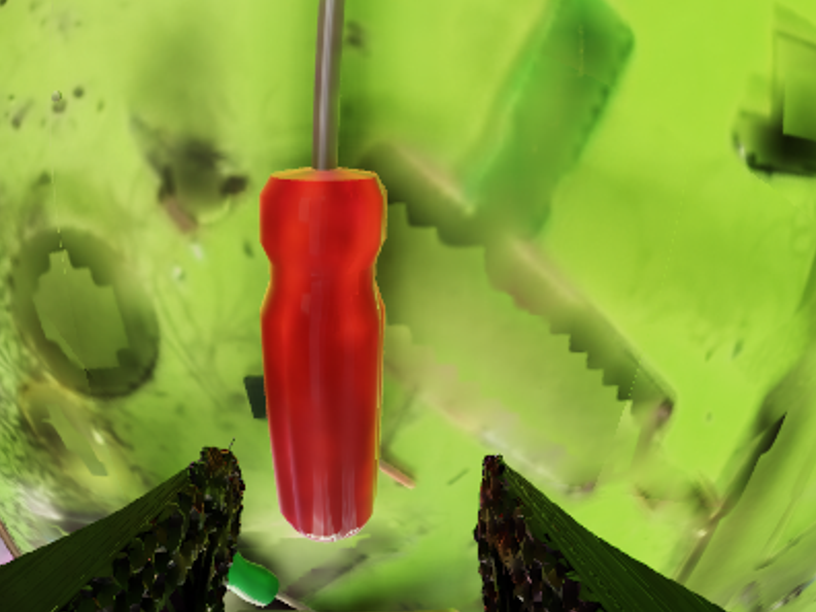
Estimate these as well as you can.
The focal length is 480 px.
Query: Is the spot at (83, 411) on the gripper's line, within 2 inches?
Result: No
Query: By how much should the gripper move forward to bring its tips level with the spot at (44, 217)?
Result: About 2.0 inches
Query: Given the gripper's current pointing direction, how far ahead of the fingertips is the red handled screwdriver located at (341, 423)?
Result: About 0.9 inches
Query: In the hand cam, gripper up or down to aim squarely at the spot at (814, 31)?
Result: Up
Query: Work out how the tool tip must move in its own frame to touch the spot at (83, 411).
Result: 4.2 inches to the left; 0.8 inches down; 2.0 inches forward
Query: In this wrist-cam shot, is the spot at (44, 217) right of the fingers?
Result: No
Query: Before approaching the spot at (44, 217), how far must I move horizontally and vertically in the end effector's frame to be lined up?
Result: 3.9 inches to the left; 2.0 inches up
